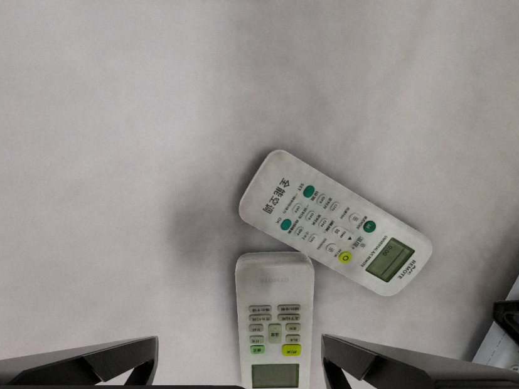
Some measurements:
(1) Is the robot's tool lined up with the white remote at [275, 288], allowing 2 inches of error?
(A) Yes (B) No
Solution: A
(2) Which way must you shift to be aligned with the spot at pixel [201, 376]: left or right?
(A) left (B) right
Solution: A
(3) How close are the fingertips to the spot at pixel [326, 39], distance-wise?
(A) 6.8 inches (B) 4.4 inches
Solution: A
(4) How far is the white remote at [275, 288] in front of your fingers, counting only the gripper's forward direction?
(A) 4.6 inches (B) 2.1 inches (C) 21.7 inches (D) 10.0 inches
Solution: B
(5) Does the end effector need a leftward or rightward shift to align with the spot at pixel [455, 216]?
(A) left (B) right
Solution: B
